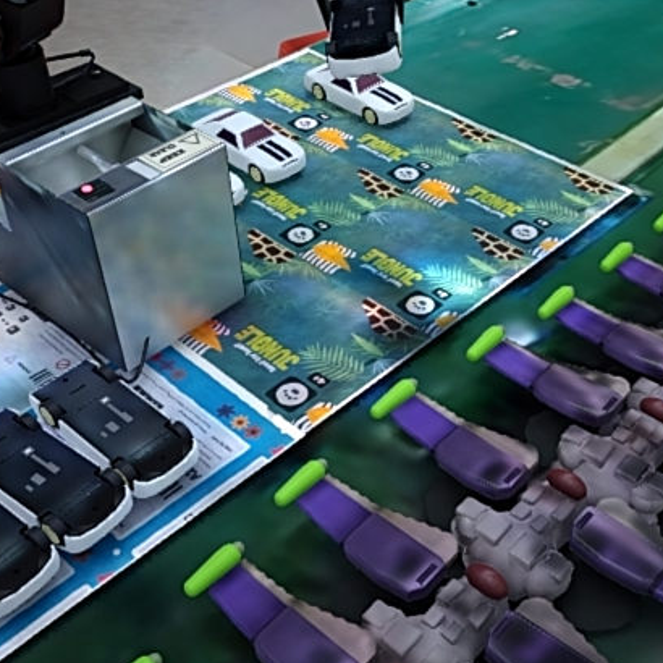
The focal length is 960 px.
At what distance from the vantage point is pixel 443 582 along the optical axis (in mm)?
587

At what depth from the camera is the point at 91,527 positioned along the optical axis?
596mm

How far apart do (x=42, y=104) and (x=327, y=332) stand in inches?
17.67

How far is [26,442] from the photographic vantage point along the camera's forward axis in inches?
25.43

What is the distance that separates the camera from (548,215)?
2.876 feet

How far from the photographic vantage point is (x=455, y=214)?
88.5 centimetres

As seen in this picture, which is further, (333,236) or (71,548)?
(333,236)

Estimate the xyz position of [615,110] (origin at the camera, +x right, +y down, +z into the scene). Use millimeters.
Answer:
(310, -241, 1026)

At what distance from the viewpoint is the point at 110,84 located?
3.481 ft

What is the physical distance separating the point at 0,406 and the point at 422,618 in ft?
1.189

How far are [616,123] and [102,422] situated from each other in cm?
64.1

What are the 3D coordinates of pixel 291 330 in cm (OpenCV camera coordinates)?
(-3.1, -0.1, 77.1)

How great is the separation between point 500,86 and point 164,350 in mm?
538

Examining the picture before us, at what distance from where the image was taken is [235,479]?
25.87 inches

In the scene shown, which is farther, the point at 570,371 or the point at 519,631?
the point at 570,371

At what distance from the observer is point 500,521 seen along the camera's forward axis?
0.579 m
